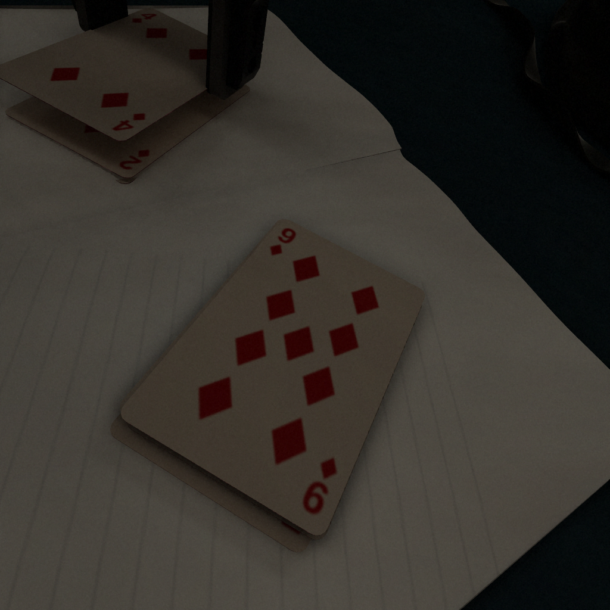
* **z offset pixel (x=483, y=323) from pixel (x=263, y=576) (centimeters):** 6
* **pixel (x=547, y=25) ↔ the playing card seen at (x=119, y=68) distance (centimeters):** 38
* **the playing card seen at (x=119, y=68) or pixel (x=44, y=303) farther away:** playing card seen at (x=119, y=68)
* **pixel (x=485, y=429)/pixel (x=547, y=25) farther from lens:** pixel (x=547, y=25)
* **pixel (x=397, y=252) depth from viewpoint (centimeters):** 17
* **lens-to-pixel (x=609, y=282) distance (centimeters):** 20
